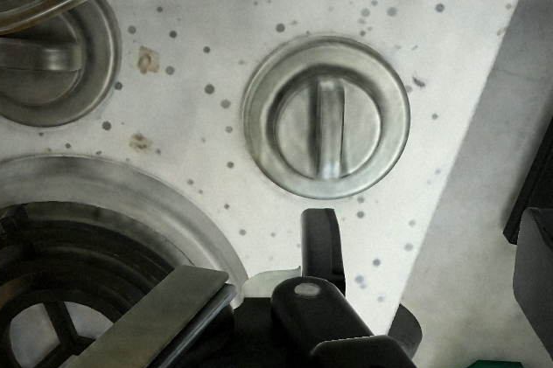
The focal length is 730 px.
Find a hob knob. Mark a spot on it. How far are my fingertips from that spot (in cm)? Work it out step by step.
Where the fingertips would meet: pixel (422, 240), depth: about 16.6 cm
Hob knob: pixel (321, 119), depth: about 21.6 cm
Forward = object depth - fingertip depth = 21.6 - 16.6 = 5.0 cm
Right of the fingertips: about -1.6 cm
Down from the fingertips: about -3.3 cm
Straight-line distance = sqrt(forward^2 + right^2 + down^2) = sqrt(5.0^2 + (-1.6)^2 + (-3.3)^2) = 6.2 cm
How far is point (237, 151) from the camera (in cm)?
24.3
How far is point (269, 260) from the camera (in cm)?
25.7
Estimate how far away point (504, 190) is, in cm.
83.9
